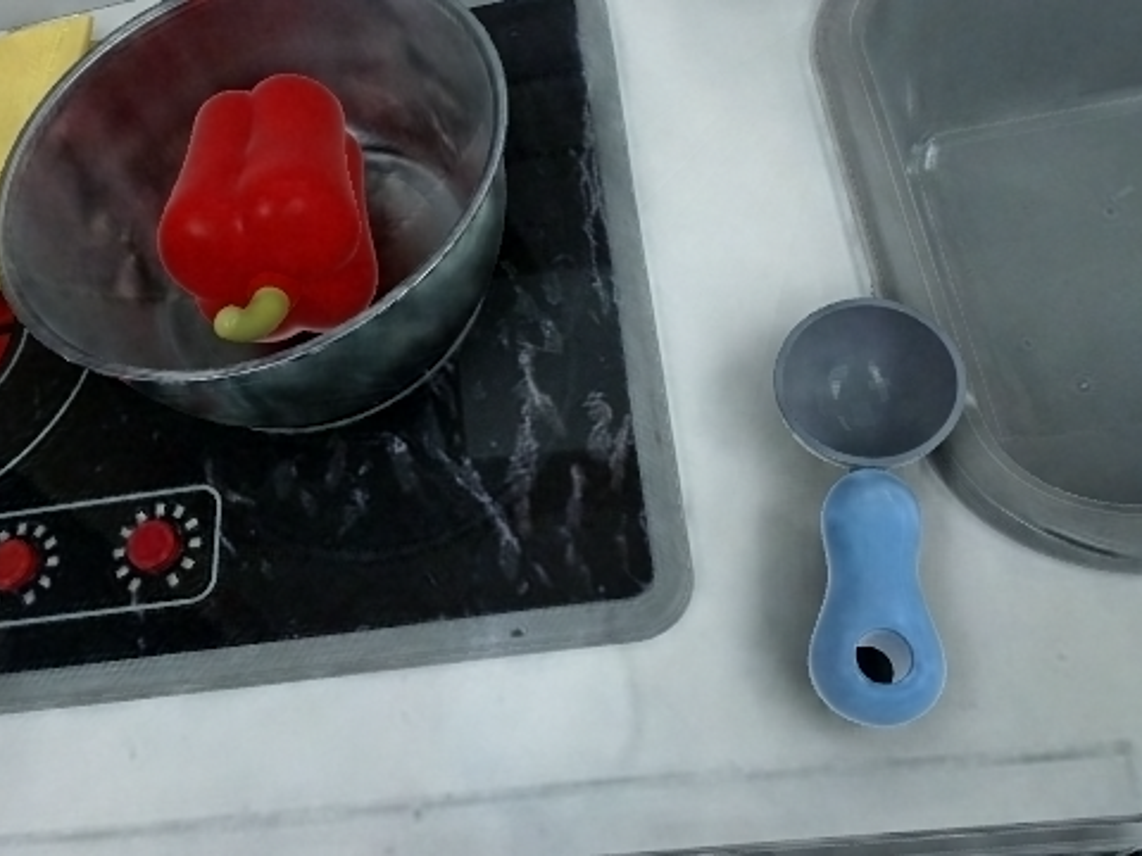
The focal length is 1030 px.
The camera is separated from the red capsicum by 222 mm.
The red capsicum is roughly 50 mm across.
